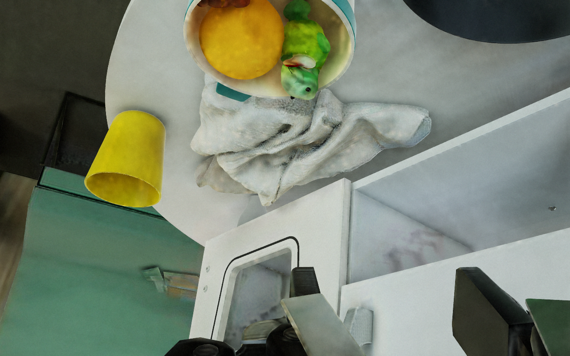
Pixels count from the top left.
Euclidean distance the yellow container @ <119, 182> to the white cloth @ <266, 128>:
19 cm
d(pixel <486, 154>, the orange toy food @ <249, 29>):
22 cm
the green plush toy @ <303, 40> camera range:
44 cm
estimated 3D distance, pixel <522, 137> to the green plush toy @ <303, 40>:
19 cm
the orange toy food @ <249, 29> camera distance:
42 cm
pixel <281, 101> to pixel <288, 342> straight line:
43 cm
